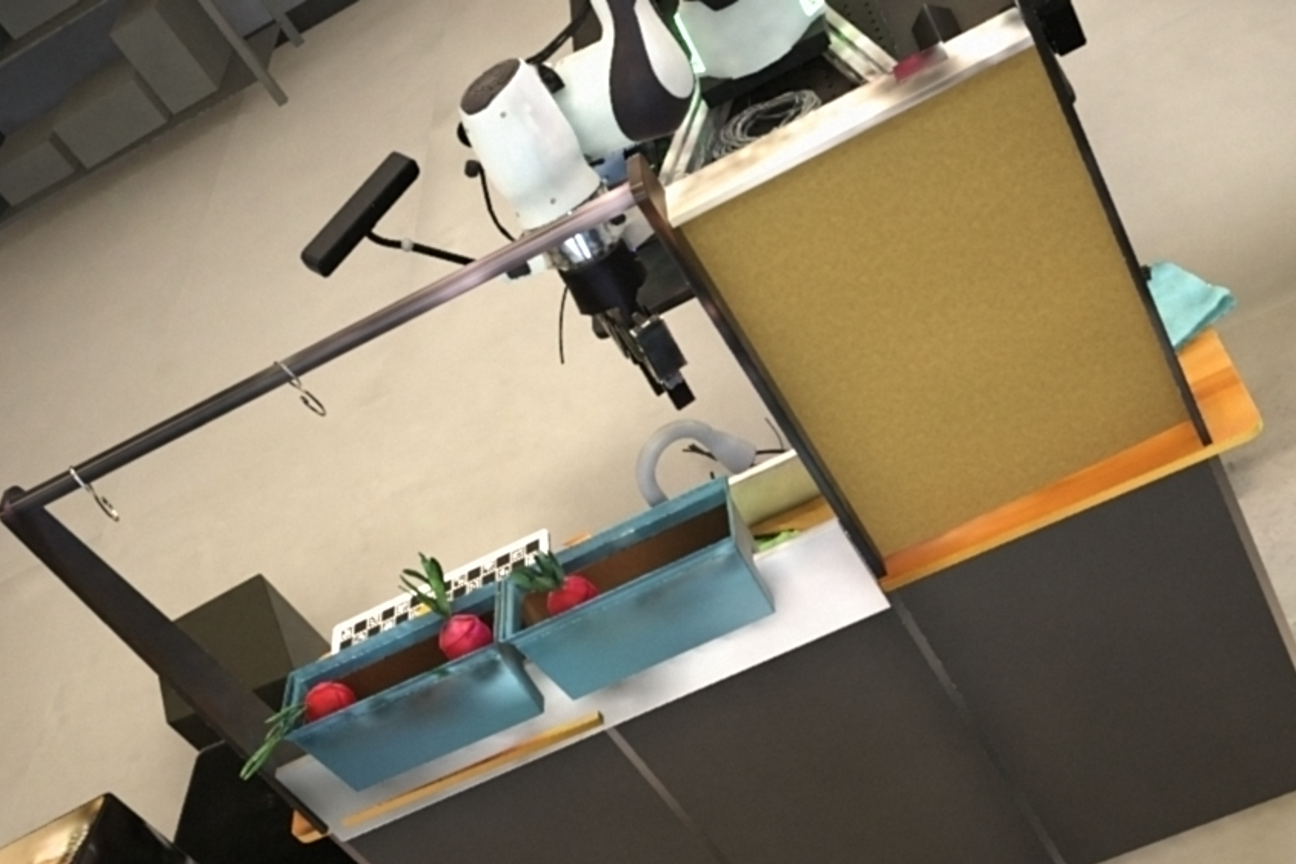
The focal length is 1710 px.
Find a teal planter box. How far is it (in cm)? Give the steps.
Position in the image: (664, 563)
Opposite edges: (516, 645), (754, 541)
Apparent size = sqrt((754 - 516)^2 + (645 - 541)^2) = 260 px
Actual size ≈ 25.6 cm
Depth = focal length * actual size / apparent size = 1710 * 25.6 / 260 = 168.4 cm
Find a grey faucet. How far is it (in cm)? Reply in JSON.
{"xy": [724, 449], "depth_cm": 172.2}
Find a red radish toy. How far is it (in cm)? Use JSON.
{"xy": [455, 634], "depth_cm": 172.6}
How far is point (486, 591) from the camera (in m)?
1.761
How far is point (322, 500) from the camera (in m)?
3.553
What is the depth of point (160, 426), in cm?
156.7
